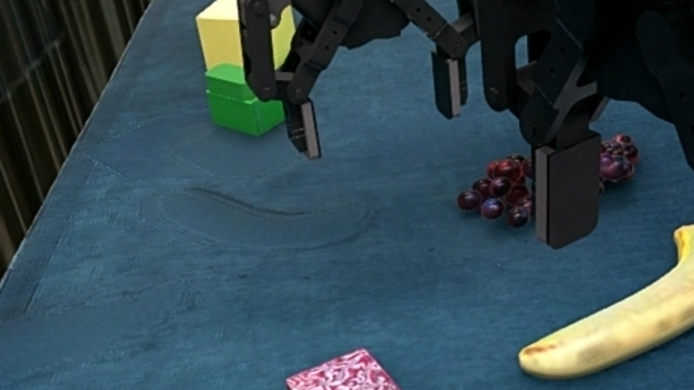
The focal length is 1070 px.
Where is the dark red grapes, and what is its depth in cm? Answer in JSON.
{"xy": [510, 173], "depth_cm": 82.9}
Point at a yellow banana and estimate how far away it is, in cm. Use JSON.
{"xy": [619, 323], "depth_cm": 67.2}
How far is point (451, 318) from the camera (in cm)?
74.9
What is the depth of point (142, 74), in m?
1.203
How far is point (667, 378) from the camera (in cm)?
66.3
